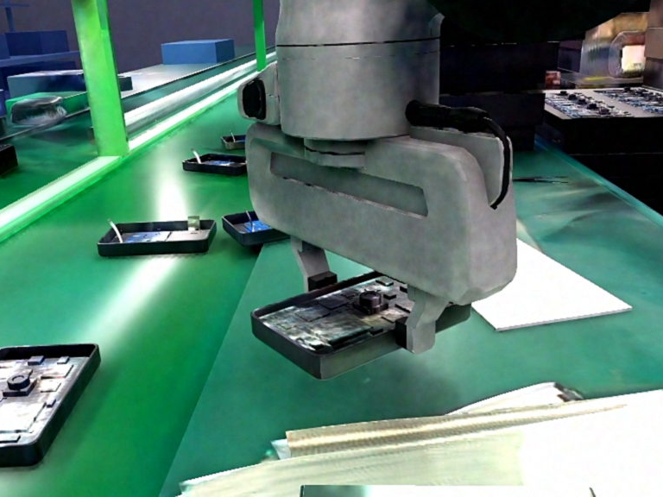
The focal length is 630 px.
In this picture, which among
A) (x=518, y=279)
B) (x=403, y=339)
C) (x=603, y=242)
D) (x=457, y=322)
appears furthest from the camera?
(x=603, y=242)

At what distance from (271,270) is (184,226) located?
0.197 meters

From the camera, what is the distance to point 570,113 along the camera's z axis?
3.850ft

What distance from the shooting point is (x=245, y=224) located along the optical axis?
728 mm

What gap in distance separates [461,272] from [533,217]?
47.9 centimetres

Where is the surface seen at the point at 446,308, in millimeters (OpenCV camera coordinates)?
(70, 36, 385)

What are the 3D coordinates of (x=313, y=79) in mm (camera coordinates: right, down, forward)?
(-9, -83, 314)

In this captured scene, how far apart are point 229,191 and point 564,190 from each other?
474mm

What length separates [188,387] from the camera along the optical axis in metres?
0.441

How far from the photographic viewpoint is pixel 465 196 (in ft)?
0.935

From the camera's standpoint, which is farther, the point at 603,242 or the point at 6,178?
the point at 6,178

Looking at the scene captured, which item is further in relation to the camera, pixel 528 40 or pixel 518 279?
pixel 518 279

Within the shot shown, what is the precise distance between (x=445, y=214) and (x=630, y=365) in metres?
0.220

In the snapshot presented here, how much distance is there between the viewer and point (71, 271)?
65.9 centimetres

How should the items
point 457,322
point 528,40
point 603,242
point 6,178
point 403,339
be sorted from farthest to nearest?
point 6,178
point 603,242
point 457,322
point 403,339
point 528,40

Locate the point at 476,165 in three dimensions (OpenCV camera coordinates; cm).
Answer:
(6.6, -3.8, 29.0)

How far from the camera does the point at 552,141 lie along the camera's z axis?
125.9 centimetres

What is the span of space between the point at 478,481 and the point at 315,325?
4.82 inches

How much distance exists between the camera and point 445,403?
0.394 meters

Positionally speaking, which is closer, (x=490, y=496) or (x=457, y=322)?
(x=490, y=496)

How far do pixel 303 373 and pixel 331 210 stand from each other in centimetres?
12.6

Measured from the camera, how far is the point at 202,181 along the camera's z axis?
39.97 inches

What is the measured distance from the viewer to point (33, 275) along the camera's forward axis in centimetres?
65.1
